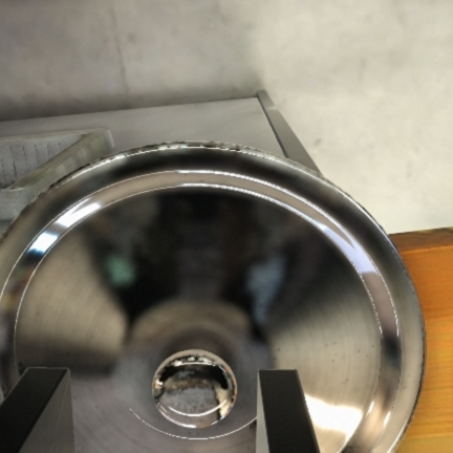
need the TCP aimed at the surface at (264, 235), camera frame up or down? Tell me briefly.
It's up.

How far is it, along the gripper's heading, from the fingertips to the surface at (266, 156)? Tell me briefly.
About 18 mm along the axis.

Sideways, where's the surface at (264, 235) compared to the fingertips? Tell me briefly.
Just about 19 mm right.

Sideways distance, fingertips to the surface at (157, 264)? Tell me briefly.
About 3 mm left.

